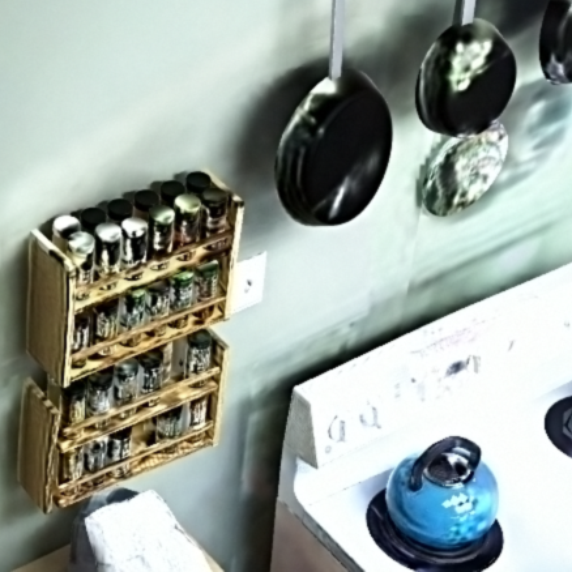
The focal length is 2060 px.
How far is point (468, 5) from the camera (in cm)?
330.7
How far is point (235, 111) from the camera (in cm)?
328.1
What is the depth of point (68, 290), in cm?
308.4
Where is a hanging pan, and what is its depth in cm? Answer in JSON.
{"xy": [481, 67], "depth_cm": 331.4}
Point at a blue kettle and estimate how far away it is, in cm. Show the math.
Position in the image: (440, 507)
Edge pixels: (392, 519), (494, 474)
Span in the image = sqrt((494 - 392)^2 + (519 - 474)^2) = 111 px
Real span: about 20.0 cm
Distance = focal length * real span / span in the image = 2060 * 20.0 / 111 = 371.2 cm
